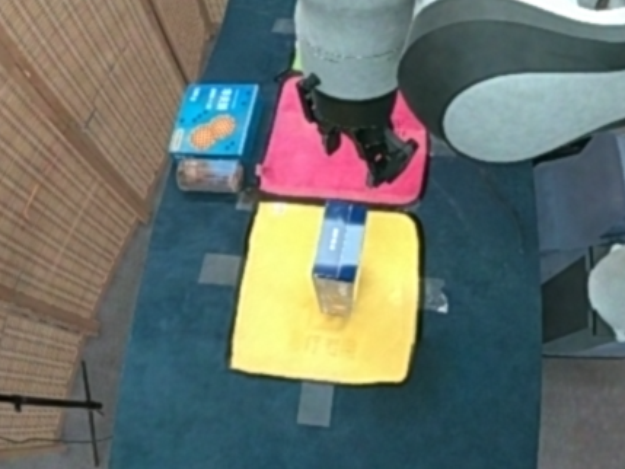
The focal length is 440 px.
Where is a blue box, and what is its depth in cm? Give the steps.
Pixel: (331, 268)
Edge pixels: (314, 254), (361, 262)
Size in the image = √((361 - 314)² + (262 - 254)²) = 48 px
Physical size ≈ 5.5 cm
Depth = focal length × physical size / size in the image = 440 × 5.5 / 48 = 50.4 cm
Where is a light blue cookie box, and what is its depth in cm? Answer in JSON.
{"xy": [220, 108], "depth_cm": 77.5}
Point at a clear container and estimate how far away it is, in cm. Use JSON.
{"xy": [228, 182], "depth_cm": 72.6}
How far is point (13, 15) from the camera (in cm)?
64.8
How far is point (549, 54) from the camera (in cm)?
15.5
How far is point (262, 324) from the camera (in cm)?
69.2
